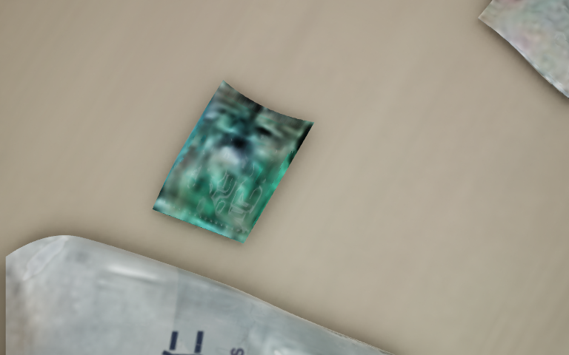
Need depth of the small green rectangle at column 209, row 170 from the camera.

About 77.4 centimetres.

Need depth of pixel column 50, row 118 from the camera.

About 79.1 centimetres.

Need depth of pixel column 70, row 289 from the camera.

About 74.4 centimetres.

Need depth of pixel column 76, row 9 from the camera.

About 80.7 centimetres.

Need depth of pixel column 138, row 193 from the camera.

About 78.2 centimetres.

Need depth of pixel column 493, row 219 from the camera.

About 78.4 centimetres.

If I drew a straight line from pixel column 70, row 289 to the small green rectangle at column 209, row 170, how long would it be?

About 6.8 centimetres.

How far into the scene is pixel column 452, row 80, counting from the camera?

About 80.3 centimetres.

